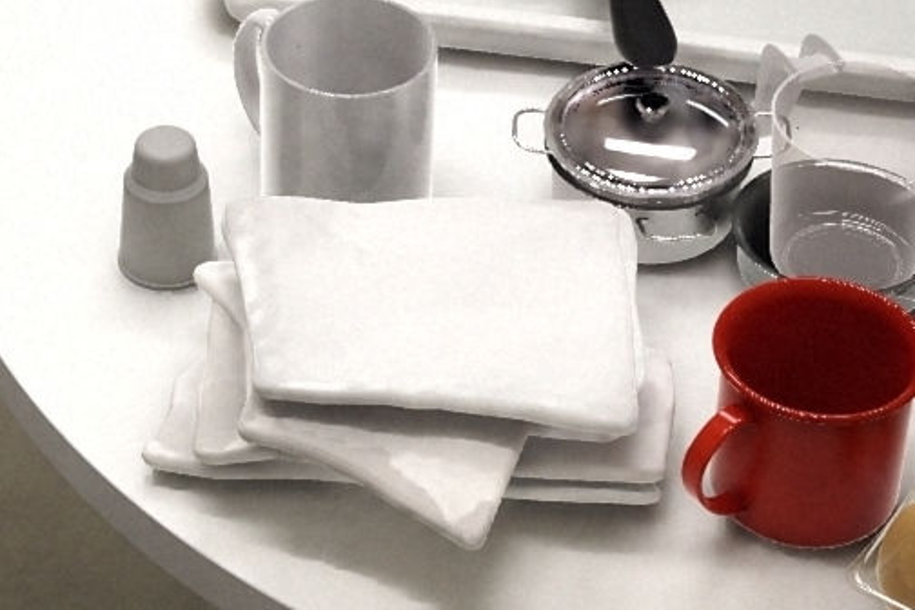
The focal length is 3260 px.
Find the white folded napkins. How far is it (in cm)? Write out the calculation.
Pixel: (376, 302)
Edge pixels: (189, 365), (673, 379)
Apparent size = √((673 - 189)² + (379 - 365)²) = 484 px
Actual size ≈ 21.2 cm
Depth = focal length · actual size / apparent size = 3260 · 21.2 / 484 = 142.8 cm
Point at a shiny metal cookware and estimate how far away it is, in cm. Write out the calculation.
Pixel: (609, 124)
Edge pixels: (550, 127), (754, 127)
Apparent size = 754 - 550 = 204 px
Actual size ≈ 9.5 cm
Depth = focal length · actual size / apparent size = 3260 · 9.5 / 204 = 151.8 cm
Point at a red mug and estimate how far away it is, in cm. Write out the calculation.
Pixel: (830, 480)
Edge pixels: (776, 542), (836, 279)
Apparent size = √((836 - 776)² + (542 - 279)²) = 270 px
Actual size ≈ 11.4 cm
Depth = focal length · actual size / apparent size = 3260 · 11.4 / 270 = 137.6 cm
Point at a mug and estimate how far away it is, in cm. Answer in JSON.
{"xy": [362, 140], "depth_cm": 147.8}
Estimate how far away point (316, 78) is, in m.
1.552
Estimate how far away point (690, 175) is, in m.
1.497
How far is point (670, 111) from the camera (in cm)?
152.4
